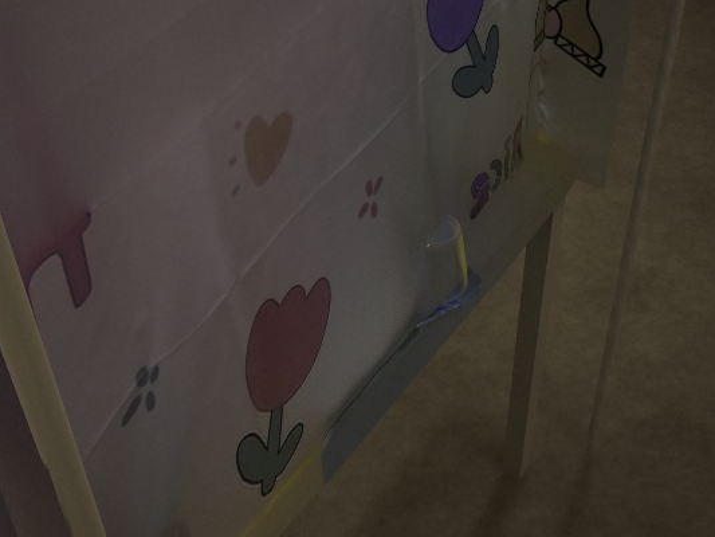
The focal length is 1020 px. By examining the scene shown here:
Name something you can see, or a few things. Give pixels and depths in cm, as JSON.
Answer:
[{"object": "clear cup", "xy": [439, 250], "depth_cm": 123.2}]

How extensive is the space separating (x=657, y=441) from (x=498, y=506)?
364 mm

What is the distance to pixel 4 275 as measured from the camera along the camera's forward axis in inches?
18.53

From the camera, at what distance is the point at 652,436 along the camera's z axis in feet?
6.732

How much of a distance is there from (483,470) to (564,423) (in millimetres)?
208

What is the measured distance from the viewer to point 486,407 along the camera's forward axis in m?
2.120

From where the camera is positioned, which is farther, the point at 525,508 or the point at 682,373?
the point at 682,373

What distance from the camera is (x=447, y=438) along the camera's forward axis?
2.062m

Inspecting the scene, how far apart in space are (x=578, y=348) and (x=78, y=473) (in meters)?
1.784

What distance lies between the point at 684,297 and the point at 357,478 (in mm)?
896

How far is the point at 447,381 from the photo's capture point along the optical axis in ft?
7.137

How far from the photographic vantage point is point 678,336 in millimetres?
2258

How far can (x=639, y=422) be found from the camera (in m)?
2.081

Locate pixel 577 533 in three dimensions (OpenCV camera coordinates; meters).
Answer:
(0.404, 0.487, 1.889)

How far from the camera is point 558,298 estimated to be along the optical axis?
2.357 meters

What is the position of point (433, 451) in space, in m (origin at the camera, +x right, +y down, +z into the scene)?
(0.152, 0.364, 2.038)

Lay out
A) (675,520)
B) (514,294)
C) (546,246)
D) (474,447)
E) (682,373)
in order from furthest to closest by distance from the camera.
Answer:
(514,294)
(682,373)
(474,447)
(675,520)
(546,246)

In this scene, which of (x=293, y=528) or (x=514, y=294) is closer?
(x=293, y=528)
